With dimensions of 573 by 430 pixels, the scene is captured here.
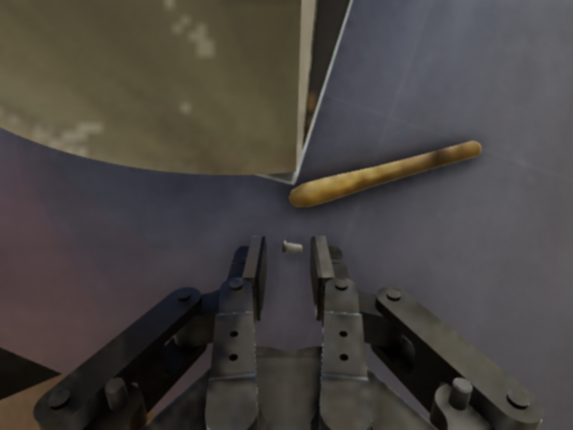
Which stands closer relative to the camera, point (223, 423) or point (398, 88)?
point (223, 423)

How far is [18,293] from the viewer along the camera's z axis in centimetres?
20.8

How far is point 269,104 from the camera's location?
8.9cm

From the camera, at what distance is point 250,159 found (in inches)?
5.18

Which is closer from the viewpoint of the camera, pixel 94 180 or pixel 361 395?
pixel 361 395

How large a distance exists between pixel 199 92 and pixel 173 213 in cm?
14.1

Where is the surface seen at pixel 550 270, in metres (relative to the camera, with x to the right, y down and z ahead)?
(0.145, 0.030, 0.203)

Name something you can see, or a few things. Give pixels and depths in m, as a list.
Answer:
- yellow brown stick (384,172): 0.203 m

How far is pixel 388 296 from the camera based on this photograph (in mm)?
132

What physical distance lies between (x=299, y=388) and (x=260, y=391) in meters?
0.011

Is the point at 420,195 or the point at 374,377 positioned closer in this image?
the point at 374,377

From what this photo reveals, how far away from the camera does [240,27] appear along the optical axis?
61 millimetres

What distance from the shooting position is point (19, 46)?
0.067m

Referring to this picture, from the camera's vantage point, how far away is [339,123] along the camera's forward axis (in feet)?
0.720

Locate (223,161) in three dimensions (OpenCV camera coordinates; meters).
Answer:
(-0.023, -0.019, 0.133)

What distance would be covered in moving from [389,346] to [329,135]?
0.126 metres

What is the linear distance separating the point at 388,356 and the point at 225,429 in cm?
7.3

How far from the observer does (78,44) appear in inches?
2.57
